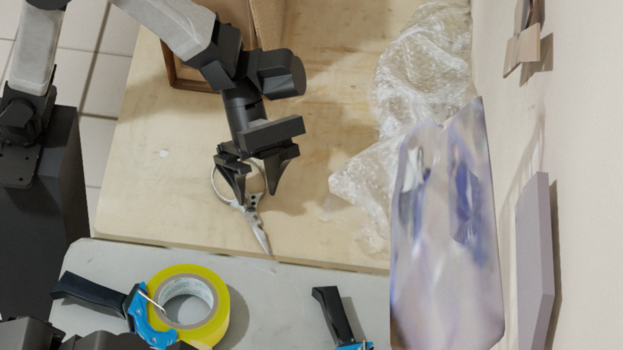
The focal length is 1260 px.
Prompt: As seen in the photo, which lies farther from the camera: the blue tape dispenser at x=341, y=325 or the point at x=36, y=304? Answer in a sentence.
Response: The point at x=36, y=304 is further away.

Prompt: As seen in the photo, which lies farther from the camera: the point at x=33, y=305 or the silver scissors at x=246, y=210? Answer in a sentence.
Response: The point at x=33, y=305 is further away.

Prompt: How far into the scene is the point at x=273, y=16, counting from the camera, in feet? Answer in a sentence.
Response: The camera is 6.6 ft from the point at x=273, y=16.

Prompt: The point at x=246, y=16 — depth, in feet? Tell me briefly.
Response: Roughly 6.3 ft.

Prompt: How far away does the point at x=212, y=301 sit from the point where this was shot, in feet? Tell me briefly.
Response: 5.8 ft or so.

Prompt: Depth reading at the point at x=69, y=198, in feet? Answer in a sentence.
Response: It's 6.6 ft away.

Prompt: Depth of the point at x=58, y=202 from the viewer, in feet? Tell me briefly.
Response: 6.4 ft, roughly.

